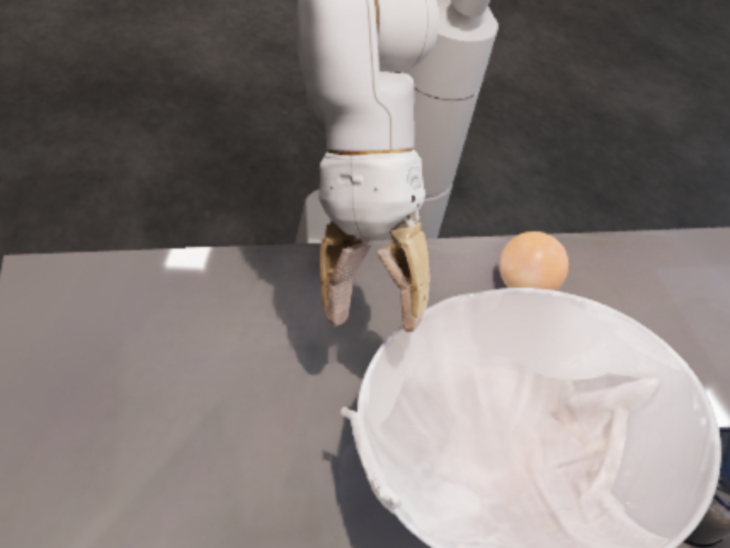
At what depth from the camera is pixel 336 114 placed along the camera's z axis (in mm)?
557

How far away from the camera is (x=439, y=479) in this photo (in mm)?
628

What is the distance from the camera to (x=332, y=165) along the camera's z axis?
574 mm

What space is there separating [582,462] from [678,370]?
131mm

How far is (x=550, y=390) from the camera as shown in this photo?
70.0 cm

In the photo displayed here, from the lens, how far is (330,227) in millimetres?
620

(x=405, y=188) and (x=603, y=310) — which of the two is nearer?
(x=405, y=188)

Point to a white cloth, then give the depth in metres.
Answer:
(555, 509), 0.612 metres

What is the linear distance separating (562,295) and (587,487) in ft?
0.640

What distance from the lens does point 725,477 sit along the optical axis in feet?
2.249

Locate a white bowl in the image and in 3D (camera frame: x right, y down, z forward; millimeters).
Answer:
(662,462), at (273, 172, 588)

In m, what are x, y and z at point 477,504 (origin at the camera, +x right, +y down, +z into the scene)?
(0.108, 0.222, 0.616)

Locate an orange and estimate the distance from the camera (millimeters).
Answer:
(518,268), 800 millimeters

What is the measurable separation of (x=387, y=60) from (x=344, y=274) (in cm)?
19.9

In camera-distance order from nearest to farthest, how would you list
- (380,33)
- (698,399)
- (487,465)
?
(380,33) < (698,399) < (487,465)

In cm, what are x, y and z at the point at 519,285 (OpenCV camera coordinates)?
(19.4, 1.4, 80.7)

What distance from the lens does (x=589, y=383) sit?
680 millimetres

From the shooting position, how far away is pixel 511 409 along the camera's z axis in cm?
70.0

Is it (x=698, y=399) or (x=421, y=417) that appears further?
(x=421, y=417)

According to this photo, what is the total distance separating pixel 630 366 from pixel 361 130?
1.183ft
